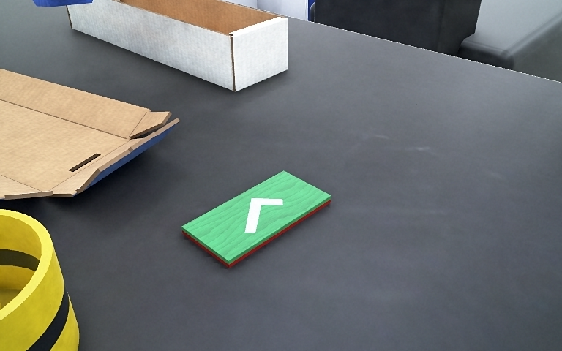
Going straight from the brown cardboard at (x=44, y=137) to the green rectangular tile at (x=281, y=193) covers 0.19 metres.
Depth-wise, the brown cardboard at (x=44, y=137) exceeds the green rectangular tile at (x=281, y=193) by 0.07 metres.
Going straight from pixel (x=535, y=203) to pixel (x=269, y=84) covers 0.24 metres.
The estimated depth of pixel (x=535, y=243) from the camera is 0.29 metres.
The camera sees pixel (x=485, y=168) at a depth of 0.35 metres.
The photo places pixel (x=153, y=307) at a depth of 0.25 metres.
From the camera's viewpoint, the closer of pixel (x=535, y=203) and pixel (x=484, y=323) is pixel (x=484, y=323).
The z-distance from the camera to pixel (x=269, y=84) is 0.47 metres.
